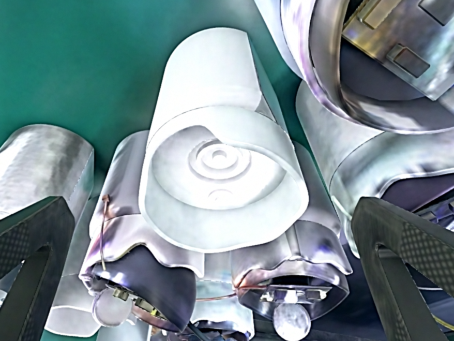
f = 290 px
Q: how far sideways is the white housing @ x=214, y=146 from the tool tip
A: That's 2 millimeters to the right.
Q: left shift needed to align gripper with the shell @ x=294, y=289? Reply YES or NO.
A: NO
Q: Based on this wrist cam shot, is the spot at pixel x=409, y=208 left of where the TCP is now? Reply YES or NO.
A: NO
Q: Which direction along the image's vertical axis must the gripper shift to point at the shell @ x=294, y=289?
A: The gripper should go down.
